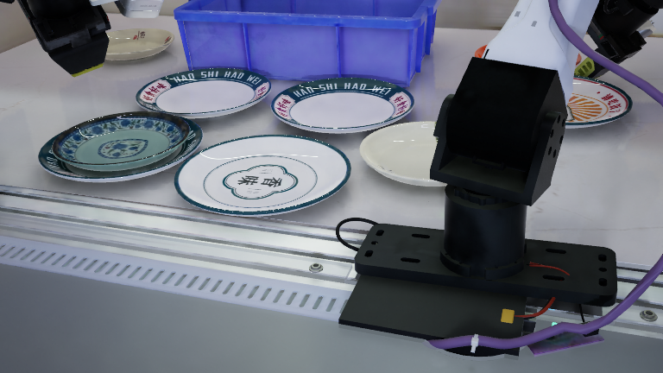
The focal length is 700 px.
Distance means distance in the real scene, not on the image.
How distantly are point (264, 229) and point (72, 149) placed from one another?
0.277m

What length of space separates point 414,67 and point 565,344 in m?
0.612

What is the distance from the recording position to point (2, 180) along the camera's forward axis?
77.3 centimetres

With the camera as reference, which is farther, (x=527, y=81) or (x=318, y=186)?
(x=318, y=186)

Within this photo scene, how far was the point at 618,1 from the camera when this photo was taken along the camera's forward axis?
86.4cm

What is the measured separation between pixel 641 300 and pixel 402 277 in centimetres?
18.6

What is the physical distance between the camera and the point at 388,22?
0.936m

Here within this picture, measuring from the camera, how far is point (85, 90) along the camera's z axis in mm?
1031

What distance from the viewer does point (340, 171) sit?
28.61 inches

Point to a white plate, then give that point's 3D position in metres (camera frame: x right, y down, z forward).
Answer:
(161, 97), at (-0.233, -0.122, 0.965)

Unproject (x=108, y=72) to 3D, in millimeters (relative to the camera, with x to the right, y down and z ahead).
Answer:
(-350, -180, 1104)

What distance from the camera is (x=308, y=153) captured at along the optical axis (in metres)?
0.778

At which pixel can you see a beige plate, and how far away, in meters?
(140, 40), 1.236 meters

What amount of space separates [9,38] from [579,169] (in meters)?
1.054

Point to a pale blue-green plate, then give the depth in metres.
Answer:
(140, 134), 0.840 metres

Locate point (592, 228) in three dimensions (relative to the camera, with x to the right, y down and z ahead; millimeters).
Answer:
(237, 38, 639)

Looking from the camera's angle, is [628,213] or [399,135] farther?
[399,135]

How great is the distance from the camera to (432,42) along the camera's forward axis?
116.6 cm

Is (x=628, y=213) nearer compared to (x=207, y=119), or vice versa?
(x=628, y=213)

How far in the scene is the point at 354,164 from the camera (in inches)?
30.54
